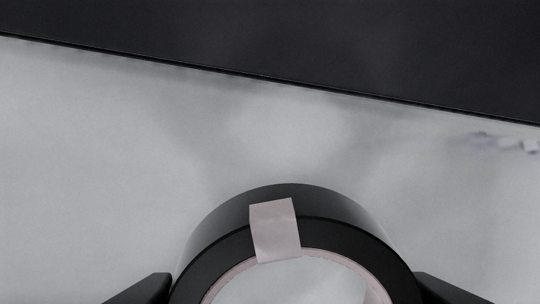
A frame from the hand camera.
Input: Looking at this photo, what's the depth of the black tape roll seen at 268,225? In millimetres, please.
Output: 85 mm.
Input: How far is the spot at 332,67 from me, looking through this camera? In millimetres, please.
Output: 128 mm.
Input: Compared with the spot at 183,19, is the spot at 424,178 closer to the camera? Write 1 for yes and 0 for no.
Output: 0
